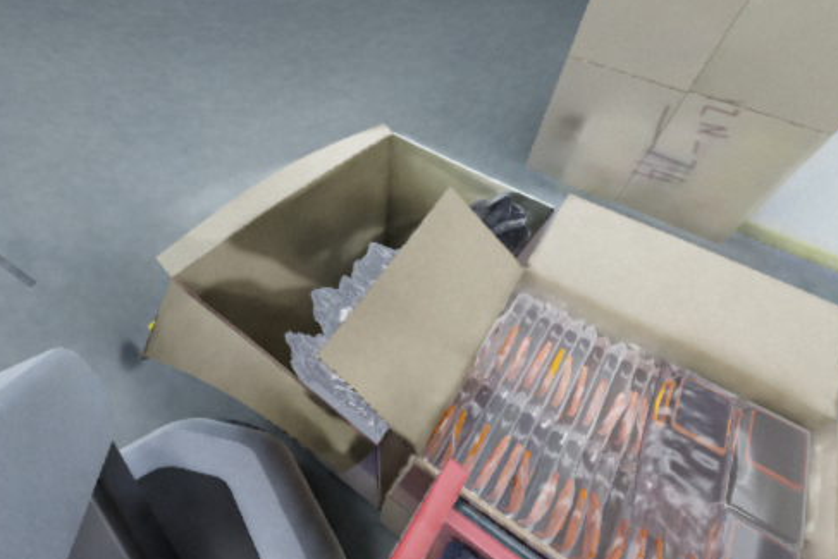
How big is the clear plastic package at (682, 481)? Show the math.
Physical span ≈ 21.7 cm
Edge pixels: (676, 551), (692, 373)
Span in pixels = sqrt((692 - 676)^2 + (551 - 373)^2) = 179 px
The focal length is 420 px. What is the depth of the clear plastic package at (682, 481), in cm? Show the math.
Distance = focal length * physical span / span in pixels = 420 * 21.7 / 179 = 50.9 cm
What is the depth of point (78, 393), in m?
0.499
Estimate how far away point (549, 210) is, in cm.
79.3
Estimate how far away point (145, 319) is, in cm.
122.2
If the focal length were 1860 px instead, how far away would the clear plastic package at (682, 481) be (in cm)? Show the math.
Distance = focal length * physical span / span in pixels = 1860 * 21.7 / 179 = 225.5 cm
